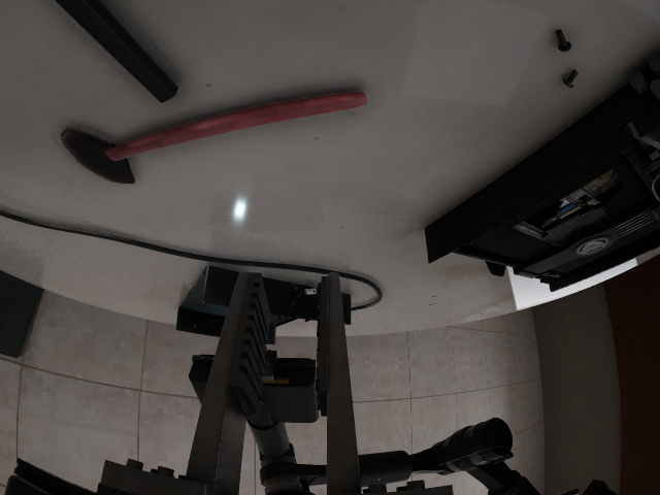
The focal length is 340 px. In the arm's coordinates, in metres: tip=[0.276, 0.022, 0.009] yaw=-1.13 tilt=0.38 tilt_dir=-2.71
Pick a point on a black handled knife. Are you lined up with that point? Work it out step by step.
Black handled knife: at (132, 63)
Spot straight below the gripper: (302, 114)
Error right in the picture ≈ -0.065 m
Error up in the picture ≈ 0.045 m
Picture right, in the arm's axes = (cos(yaw), sin(yaw)) = (cos(-1.13), sin(-1.13)) = (0.427, -0.904)
Picture up, in the arm's axes = (-sin(yaw), cos(yaw)) = (0.904, 0.427)
Move = error right × picture right + error up × picture up = -0.065 × (0.427, -0.904) + 0.045 × (0.904, 0.427) = (0.013, 0.078) m
Target = tip + move = (0.276, 0.022) + (0.013, 0.078) = (0.289, 0.100) m
Distance to move = √(0.013² + 0.078²) = 0.079 m
Lined up (within 0.02 m)? 0.079 ≥ 0.02, so no
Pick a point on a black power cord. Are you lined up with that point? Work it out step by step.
Black power cord: at (105, 237)
Spot straight below the gripper: (302, 114)
Error right in the picture ≈ -0.189 m
Error up in the picture ≈ -0.119 m
Picture right, in the arm's axes = (cos(yaw), sin(yaw)) = (cos(-1.13), sin(-1.13)) = (0.427, -0.904)
Picture up, in the arm's axes = (-sin(yaw), cos(yaw)) = (0.904, 0.427)
Move = error right × picture right + error up × picture up = -0.189 × (0.427, -0.904) + (-0.119) × (0.904, 0.427) = (-0.188, 0.120) m
Target = tip + move = (0.276, 0.022) + (-0.188, 0.120) = (0.088, 0.142) m
Distance to move = √((-0.188)² + 0.120²) = 0.223 m
Lined up (within 0.02 m)? 0.223 ≥ 0.02, so no
